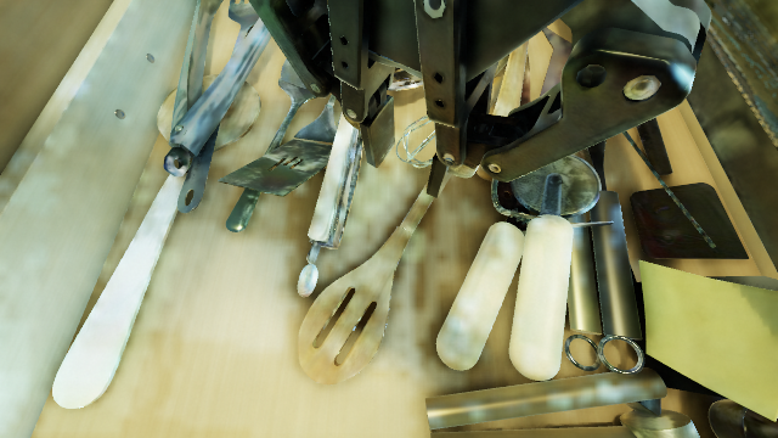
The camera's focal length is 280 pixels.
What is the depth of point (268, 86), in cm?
30.0
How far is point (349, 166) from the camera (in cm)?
22.7
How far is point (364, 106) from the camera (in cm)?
11.5
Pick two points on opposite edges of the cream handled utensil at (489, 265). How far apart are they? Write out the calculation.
True size ≈ 13.8 cm
Edges: (453, 369), (514, 195)
Apparent size = √((514 − 453)² + (369 − 195)²) = 184 px
